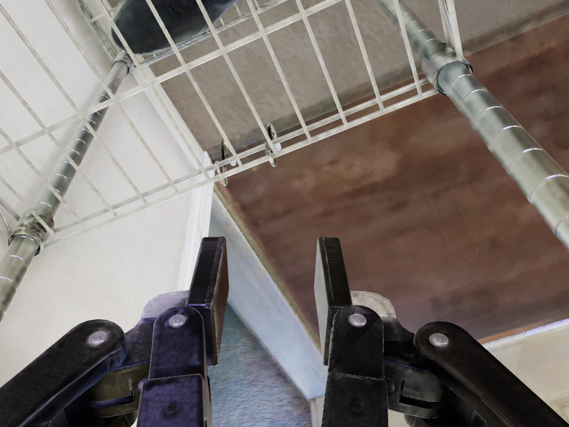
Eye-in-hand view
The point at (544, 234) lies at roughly 4.1 ft from the camera.
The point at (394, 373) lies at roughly 0.4 ft from the camera.
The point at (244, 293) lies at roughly 4.3 ft from the camera.
